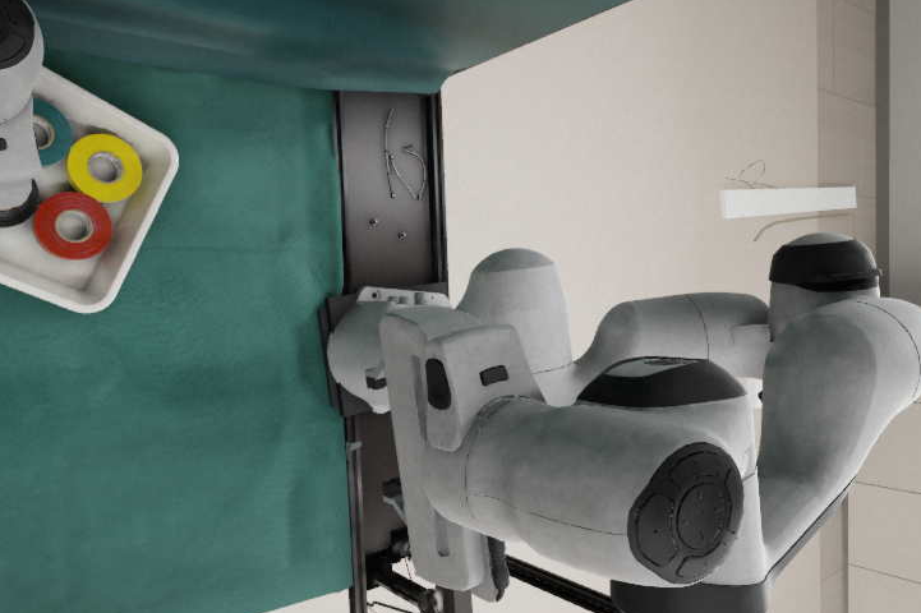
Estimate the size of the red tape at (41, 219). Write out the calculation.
Actual span ~ 7.6 cm
Edges: (72, 191), (72, 260)
Apparent span = 260 - 191 = 69 px
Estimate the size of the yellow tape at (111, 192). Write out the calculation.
Actual span ~ 7.6 cm
Edges: (89, 196), (118, 138)
Apparent span = sqrt((118 - 89)**2 + (196 - 138)**2) = 65 px
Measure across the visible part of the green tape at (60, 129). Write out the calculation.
Actual span ~ 6.3 cm
Edges: (49, 103), (58, 162)
Apparent span = sqrt((58 - 49)**2 + (162 - 103)**2) = 60 px
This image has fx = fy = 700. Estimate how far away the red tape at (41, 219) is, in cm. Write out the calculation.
Depth = focal length * actual span / apparent span = 700 * 7.6 / 69 = 77.1 cm
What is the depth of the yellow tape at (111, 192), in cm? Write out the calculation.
Depth = focal length * actual span / apparent span = 700 * 7.6 / 65 = 81.8 cm
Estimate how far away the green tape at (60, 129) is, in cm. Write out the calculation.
Depth = focal length * actual span / apparent span = 700 * 6.3 / 60 = 73.5 cm
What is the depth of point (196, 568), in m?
0.894
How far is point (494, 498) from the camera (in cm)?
39.3
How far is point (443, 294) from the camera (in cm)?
110.4
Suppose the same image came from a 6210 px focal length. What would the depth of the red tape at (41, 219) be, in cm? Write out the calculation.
Depth = focal length * actual span / apparent span = 6210 * 7.6 / 69 = 684.0 cm
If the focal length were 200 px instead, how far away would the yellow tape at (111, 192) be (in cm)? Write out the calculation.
Depth = focal length * actual span / apparent span = 200 * 7.6 / 65 = 23.4 cm
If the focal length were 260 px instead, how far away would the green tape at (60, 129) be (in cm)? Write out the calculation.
Depth = focal length * actual span / apparent span = 260 * 6.3 / 60 = 27.3 cm
